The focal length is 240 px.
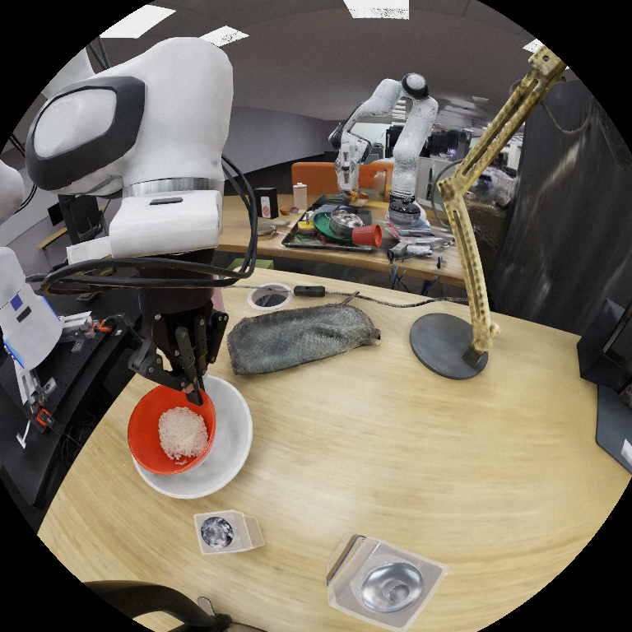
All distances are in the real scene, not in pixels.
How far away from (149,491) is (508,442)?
0.473 metres

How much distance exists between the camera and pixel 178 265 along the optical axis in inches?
3.53

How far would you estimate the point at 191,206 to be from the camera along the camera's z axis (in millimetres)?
118

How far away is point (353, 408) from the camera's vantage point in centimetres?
29.8

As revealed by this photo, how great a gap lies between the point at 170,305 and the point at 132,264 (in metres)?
0.102

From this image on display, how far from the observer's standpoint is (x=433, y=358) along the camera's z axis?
1.123 ft

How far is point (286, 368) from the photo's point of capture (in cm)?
34.1

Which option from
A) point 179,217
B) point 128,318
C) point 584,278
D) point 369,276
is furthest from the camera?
point 369,276

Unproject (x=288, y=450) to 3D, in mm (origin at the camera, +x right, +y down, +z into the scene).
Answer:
(-32, 158, 257)

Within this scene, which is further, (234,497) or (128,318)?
(128,318)

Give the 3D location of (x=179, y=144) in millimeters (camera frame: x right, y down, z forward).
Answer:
(-91, -114, 117)

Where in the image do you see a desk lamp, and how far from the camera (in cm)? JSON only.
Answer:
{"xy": [471, 346], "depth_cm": 31.5}

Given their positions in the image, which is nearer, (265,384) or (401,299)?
(265,384)

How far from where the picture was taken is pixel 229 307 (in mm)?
461

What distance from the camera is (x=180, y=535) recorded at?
16.3 cm

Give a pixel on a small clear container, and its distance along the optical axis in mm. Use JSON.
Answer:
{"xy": [233, 539], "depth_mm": 123}

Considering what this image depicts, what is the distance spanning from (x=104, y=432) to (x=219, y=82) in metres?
0.449

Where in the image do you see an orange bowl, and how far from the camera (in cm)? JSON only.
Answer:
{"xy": [146, 443], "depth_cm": 20.3}

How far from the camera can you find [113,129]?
0.080 meters

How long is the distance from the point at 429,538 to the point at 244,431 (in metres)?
0.239

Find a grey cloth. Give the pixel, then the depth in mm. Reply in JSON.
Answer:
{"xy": [274, 352], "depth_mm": 357}
